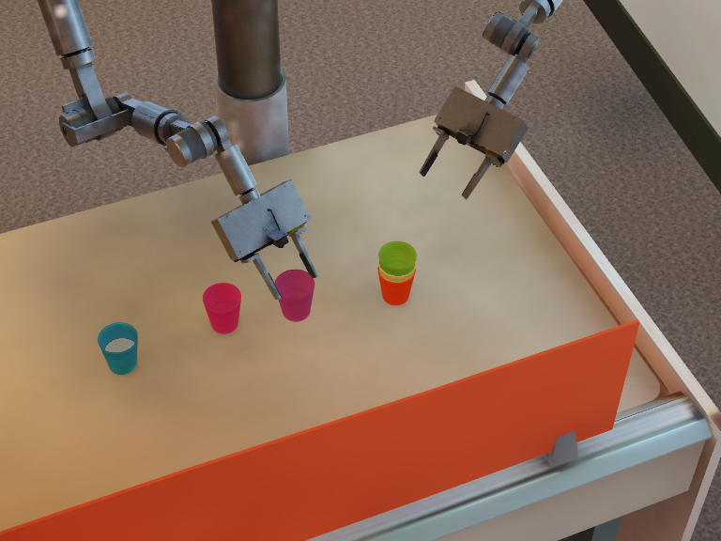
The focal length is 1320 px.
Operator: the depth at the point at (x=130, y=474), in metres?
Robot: 2.39
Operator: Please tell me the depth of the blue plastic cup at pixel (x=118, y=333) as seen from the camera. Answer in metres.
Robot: 2.54
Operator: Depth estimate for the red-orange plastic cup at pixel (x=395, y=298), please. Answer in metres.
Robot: 2.64
